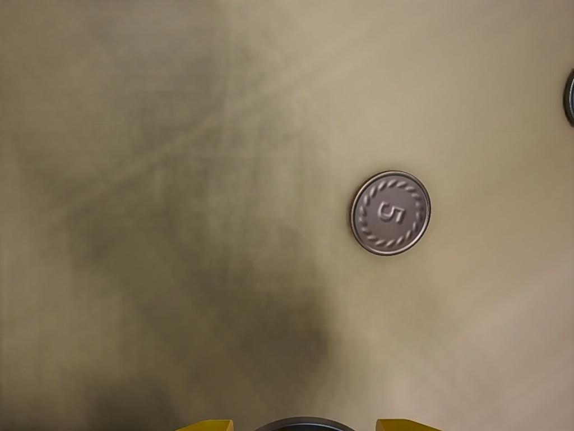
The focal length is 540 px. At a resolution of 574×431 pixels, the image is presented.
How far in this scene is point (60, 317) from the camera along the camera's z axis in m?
0.136

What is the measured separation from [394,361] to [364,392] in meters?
0.013

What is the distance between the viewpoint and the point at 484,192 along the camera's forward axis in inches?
6.20

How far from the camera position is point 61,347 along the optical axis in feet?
0.450

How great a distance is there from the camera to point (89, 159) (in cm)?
12.9

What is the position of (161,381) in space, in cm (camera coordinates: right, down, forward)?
(-3.4, 4.5, 14.6)

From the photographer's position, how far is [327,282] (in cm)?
15.2

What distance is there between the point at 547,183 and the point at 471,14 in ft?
0.184

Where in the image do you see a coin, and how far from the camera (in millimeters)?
(373, 218), 148 millimeters

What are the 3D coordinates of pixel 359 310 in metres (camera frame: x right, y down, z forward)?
(0.021, 0.028, 0.156)

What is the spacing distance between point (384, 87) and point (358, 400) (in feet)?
0.303

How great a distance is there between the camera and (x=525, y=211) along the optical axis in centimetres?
16.3

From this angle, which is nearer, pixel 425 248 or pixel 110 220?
pixel 110 220

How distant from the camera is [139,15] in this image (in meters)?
0.124

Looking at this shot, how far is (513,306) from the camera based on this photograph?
0.556 ft

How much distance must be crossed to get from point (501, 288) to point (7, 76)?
147 millimetres

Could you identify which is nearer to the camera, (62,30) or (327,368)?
(62,30)
